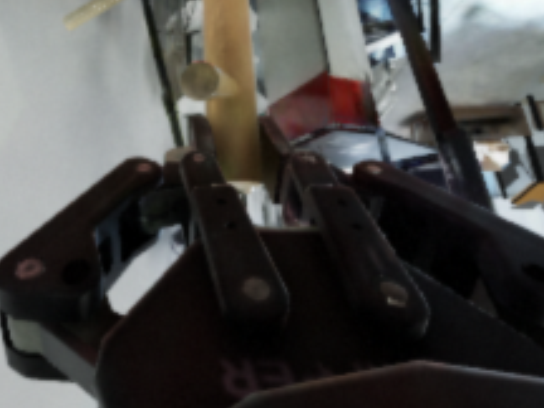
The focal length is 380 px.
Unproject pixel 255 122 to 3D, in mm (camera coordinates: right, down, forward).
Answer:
(-9, -36, 158)

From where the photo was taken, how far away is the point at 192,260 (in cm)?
9.1

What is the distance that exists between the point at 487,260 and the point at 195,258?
6.8cm

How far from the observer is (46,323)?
7.6 centimetres

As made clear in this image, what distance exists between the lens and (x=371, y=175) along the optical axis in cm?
13.1

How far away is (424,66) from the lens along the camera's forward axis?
0.563 meters

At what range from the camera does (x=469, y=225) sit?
0.118 metres

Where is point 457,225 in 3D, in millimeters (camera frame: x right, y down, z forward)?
(43, 1, 119)

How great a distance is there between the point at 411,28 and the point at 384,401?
622 mm

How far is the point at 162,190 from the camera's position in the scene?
11.6 cm

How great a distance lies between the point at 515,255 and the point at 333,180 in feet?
0.135

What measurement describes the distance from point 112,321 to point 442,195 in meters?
0.095

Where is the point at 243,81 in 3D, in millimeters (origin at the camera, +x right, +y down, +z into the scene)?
(-14, -53, 154)

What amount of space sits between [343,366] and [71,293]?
5.0 cm

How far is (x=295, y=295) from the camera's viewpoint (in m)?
0.089

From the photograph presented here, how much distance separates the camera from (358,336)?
8.5cm

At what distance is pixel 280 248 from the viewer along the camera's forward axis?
0.328ft
